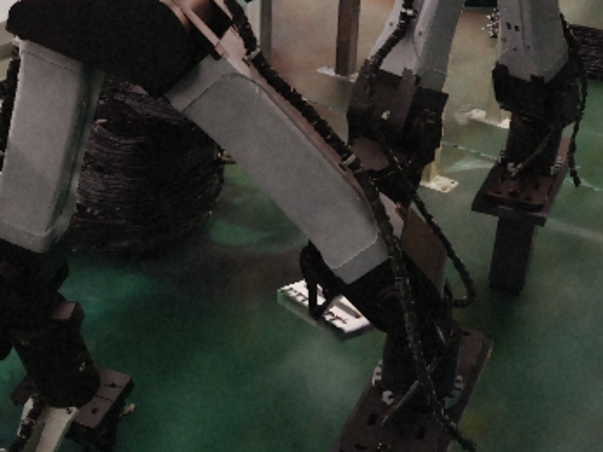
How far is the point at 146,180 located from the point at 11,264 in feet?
1.583

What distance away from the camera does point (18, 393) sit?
2.992 ft

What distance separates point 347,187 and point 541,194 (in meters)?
0.468

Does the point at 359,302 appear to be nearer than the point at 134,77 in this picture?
No

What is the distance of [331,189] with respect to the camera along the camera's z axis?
2.314 ft

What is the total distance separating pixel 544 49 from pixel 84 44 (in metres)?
0.555

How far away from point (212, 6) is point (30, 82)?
14.1 centimetres

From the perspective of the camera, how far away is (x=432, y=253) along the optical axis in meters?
0.747

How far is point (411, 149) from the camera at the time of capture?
90.4cm

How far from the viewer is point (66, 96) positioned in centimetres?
71.0

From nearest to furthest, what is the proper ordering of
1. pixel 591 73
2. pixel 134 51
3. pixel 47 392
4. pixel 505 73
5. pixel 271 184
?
1. pixel 134 51
2. pixel 271 184
3. pixel 47 392
4. pixel 505 73
5. pixel 591 73

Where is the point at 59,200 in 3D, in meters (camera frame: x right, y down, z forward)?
(-0.187, -0.020, 0.762)

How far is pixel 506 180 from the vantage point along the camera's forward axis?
1.140 meters

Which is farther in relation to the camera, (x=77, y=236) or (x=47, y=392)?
(x=77, y=236)

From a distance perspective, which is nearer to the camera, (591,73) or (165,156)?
(165,156)

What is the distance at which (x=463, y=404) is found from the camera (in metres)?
0.806

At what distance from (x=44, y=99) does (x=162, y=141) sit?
1.779 ft

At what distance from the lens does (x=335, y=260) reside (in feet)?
2.386

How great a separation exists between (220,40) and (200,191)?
62.7cm

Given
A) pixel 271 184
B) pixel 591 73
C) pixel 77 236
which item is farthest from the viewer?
pixel 591 73

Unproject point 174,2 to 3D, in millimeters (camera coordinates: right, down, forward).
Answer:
(-83, -145, 651)

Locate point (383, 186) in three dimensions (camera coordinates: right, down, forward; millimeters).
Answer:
(77, -37, 921)

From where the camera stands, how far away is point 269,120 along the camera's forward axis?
688 millimetres
